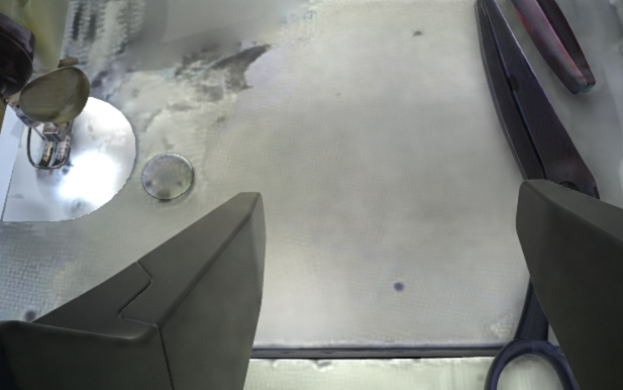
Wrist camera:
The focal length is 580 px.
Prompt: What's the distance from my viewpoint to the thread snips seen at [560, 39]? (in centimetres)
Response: The camera is 27.8cm from the thread snips seen at [560, 39].

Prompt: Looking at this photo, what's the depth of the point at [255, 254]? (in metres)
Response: Maybe 0.098m.

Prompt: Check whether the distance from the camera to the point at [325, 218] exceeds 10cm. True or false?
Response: True.

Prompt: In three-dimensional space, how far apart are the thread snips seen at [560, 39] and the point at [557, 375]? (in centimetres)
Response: approx 15.5cm

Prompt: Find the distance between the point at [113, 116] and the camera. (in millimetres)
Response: The camera is 277mm from the point at [113, 116].

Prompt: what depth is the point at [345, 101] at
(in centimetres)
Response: 27.8cm.

